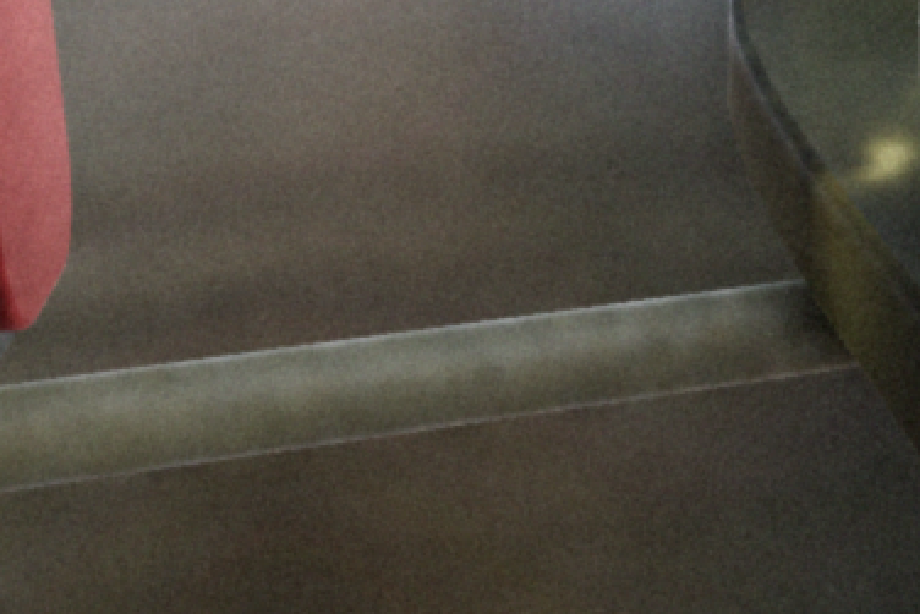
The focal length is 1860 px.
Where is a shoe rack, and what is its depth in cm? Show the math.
Pixel: (541, 363)
Edge pixels: (360, 337), (374, 437)
Size in pixels = sqrt((374 - 360)**2 + (437 - 337)**2) = 101 px
Physical size ~ 1.2 cm
Distance from the camera = focal length * physical size / size in pixels = 1860 * 1.2 / 101 = 22.1 cm
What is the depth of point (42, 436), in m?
0.20
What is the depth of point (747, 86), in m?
0.25
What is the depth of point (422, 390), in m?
0.22
